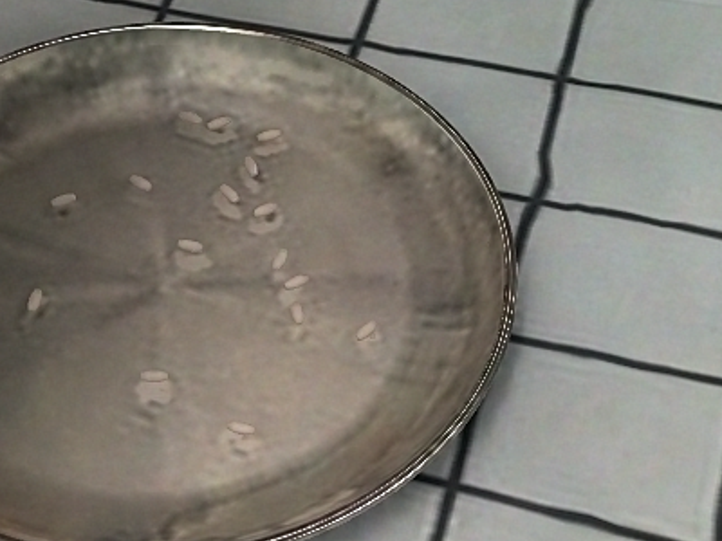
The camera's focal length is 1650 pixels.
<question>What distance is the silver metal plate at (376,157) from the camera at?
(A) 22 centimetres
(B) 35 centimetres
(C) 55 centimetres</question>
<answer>(B) 35 centimetres</answer>
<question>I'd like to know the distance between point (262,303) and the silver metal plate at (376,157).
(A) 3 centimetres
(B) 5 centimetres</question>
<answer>(B) 5 centimetres</answer>
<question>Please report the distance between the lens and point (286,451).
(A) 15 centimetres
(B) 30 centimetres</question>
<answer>(B) 30 centimetres</answer>
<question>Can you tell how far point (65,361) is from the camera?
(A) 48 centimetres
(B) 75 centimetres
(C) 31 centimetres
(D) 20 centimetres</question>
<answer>(C) 31 centimetres</answer>
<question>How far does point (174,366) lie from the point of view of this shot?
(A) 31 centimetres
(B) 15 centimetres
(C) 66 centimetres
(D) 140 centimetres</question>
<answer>(A) 31 centimetres</answer>
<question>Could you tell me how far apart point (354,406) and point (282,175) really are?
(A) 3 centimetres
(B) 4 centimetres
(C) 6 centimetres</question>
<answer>(C) 6 centimetres</answer>
